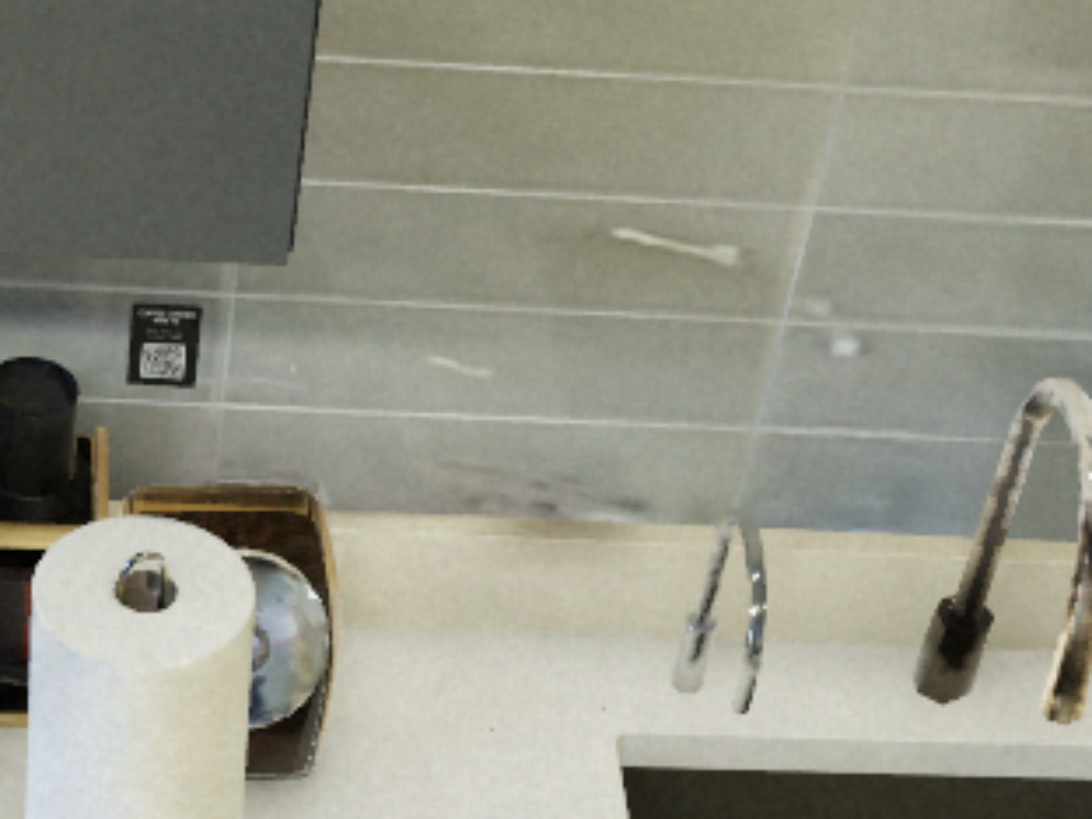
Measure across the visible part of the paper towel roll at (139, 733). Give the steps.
True size ≈ 14.6 cm
Endpoints: (28, 729), (248, 737)
Apparent size = √((248 - 28)² + (737 - 729)²) = 220 px
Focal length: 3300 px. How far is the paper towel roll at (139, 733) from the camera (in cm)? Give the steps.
Distance from the camera = focal length × true size / apparent size = 3300 × 14.6 / 220 = 219.0 cm
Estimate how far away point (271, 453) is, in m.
2.484
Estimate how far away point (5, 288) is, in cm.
235.0
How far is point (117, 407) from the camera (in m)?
2.440
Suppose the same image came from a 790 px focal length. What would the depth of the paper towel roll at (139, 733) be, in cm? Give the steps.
Distance from the camera = focal length × true size / apparent size = 790 × 14.6 / 220 = 52.4 cm
